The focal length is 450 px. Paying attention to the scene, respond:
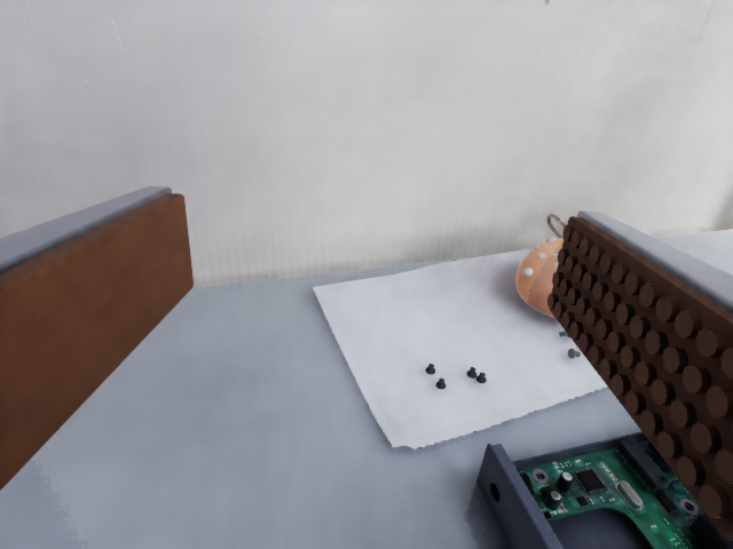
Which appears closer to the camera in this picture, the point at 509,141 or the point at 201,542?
the point at 201,542

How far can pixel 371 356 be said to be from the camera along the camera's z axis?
0.240 metres

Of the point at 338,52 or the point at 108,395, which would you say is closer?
the point at 108,395

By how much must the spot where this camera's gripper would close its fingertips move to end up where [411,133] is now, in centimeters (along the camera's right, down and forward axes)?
(2.8, -8.3, 19.0)

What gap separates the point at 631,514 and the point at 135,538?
18.2cm

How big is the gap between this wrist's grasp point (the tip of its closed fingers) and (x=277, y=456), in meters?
0.128

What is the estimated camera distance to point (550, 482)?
0.177m

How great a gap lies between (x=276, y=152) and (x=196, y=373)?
138mm

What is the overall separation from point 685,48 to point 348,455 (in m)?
0.348

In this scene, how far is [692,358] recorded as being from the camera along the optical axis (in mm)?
52

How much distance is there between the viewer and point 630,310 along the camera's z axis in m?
0.064

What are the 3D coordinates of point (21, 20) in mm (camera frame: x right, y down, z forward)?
(-164, -121, 212)

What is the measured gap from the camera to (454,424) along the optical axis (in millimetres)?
204

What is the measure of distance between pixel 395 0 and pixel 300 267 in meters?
0.177

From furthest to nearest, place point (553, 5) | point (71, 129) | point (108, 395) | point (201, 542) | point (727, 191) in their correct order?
point (727, 191) → point (553, 5) → point (71, 129) → point (108, 395) → point (201, 542)

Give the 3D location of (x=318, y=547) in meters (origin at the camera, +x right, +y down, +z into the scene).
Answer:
(-0.017, 0.097, 0.159)

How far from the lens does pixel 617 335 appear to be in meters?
0.066

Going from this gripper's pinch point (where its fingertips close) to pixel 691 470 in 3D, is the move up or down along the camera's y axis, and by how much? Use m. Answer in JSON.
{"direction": "down", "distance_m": 0.031}

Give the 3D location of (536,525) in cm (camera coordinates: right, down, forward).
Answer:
(5.4, 8.0, 14.3)

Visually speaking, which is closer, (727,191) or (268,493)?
(268,493)

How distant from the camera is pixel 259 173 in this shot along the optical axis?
28.0 cm

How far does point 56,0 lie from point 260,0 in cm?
9.5

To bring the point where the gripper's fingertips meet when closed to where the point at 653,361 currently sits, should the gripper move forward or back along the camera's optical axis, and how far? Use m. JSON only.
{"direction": "back", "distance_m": 0.043}

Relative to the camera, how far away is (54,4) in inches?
8.34

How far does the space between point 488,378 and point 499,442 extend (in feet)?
0.122

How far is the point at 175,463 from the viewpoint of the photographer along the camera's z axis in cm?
18.4

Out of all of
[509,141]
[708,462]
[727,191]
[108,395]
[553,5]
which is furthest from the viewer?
[727,191]
